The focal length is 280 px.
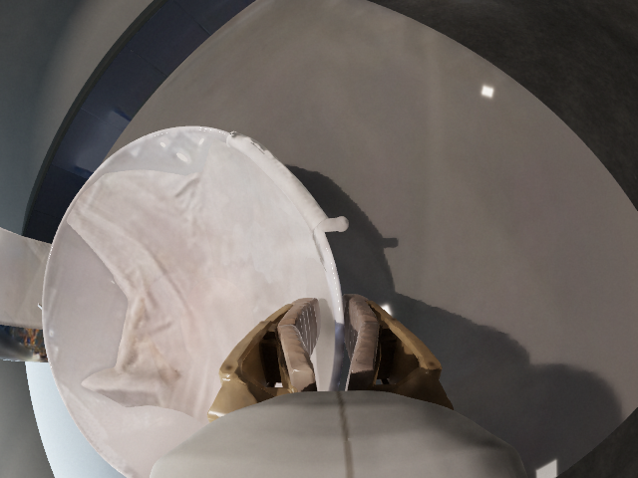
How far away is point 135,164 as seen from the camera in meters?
0.222

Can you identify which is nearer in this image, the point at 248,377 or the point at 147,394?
the point at 248,377

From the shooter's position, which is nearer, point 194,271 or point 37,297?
point 194,271

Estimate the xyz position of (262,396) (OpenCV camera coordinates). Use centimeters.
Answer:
(-1.8, 5.2, 7.9)

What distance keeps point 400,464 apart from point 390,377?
9.5cm

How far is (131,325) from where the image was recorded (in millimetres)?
247

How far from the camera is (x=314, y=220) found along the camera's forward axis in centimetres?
15.6

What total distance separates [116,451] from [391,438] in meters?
0.275

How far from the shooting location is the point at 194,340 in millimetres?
259

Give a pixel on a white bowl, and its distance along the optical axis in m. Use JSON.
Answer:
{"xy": [69, 313], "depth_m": 0.208}

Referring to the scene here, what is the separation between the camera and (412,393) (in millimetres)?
77

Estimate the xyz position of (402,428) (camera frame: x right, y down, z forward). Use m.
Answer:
(0.016, 0.037, 0.044)

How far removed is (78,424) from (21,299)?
0.448 metres

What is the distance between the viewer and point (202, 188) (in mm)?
239

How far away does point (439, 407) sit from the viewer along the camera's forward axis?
0.053 m

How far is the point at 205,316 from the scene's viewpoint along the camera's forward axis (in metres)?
0.261

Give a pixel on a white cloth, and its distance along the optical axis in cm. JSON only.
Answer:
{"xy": [223, 280], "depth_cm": 25.6}

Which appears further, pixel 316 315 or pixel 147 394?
pixel 147 394

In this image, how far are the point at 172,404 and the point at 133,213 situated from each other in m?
0.205
